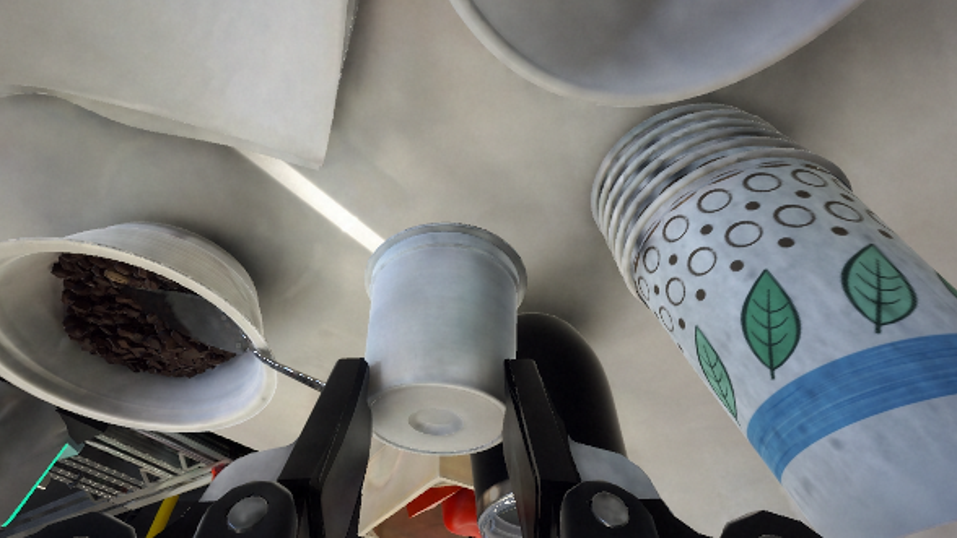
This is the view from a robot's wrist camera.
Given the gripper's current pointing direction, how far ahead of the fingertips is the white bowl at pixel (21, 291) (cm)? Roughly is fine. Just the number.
12
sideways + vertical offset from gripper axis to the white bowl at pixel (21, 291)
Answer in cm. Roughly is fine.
left 22, down 2
